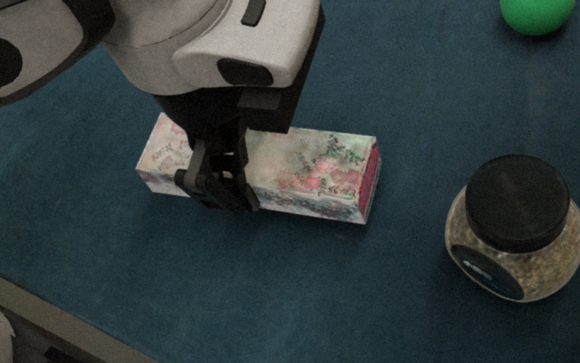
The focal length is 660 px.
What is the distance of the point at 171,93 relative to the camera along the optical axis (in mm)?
399

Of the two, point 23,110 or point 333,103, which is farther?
point 23,110

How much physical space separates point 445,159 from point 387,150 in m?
0.052

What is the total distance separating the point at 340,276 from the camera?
0.544 metres

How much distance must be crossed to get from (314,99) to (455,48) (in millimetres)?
142

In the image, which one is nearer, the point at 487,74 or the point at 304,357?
the point at 304,357

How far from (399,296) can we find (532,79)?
23.4 cm

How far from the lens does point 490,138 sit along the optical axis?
0.572 meters

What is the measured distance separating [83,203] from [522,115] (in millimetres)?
420

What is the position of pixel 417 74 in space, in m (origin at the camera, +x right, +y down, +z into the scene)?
(0.120, -0.101, 0.625)

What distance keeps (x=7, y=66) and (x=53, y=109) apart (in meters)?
0.429

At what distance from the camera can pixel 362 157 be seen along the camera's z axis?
51.0 cm

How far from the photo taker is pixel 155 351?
0.552 m

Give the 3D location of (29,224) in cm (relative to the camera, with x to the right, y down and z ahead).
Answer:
(-25.7, 4.2, 65.2)

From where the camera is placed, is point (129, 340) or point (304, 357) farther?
point (129, 340)

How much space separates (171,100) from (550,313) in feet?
1.032

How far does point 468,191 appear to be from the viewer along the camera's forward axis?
441 millimetres

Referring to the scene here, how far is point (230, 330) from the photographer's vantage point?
0.544 meters

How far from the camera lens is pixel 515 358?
479 millimetres

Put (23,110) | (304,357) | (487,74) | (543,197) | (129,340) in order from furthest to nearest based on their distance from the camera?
(23,110), (487,74), (129,340), (304,357), (543,197)

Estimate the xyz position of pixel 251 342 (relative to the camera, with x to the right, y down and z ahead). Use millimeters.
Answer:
(-32, 130, 535)

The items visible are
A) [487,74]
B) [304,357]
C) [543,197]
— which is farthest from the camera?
[487,74]

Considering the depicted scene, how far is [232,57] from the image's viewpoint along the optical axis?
1.200 feet
